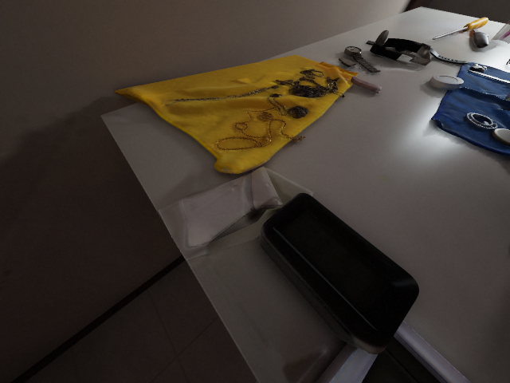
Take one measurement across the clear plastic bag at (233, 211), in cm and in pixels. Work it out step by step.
Physical size ≈ 13.8 cm
Edges: (172, 236), (301, 185)
Size in pixels = sqrt((301 - 172)^2 + (236 - 185)^2) = 139 px
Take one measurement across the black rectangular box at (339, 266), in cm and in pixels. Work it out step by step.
Physical size ≈ 6.2 cm
Edges: (310, 304), (363, 237)
Size in pixels = sqrt((363 - 310)^2 + (304 - 237)^2) = 85 px
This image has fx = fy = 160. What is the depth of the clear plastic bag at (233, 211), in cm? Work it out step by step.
Distance from the camera = focal length * physical size / size in pixels = 160 * 13.8 / 139 = 15.9 cm
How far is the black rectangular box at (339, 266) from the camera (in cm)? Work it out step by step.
Distance from the camera = focal length * physical size / size in pixels = 160 * 6.2 / 85 = 11.7 cm
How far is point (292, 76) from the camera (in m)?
0.305
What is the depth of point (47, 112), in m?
0.240
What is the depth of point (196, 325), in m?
0.770
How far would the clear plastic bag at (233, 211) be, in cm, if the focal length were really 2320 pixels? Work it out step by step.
Distance from the camera = focal length * physical size / size in pixels = 2320 * 13.8 / 139 = 230.3 cm
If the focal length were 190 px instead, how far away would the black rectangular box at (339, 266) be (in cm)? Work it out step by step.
Distance from the camera = focal length * physical size / size in pixels = 190 * 6.2 / 85 = 13.9 cm
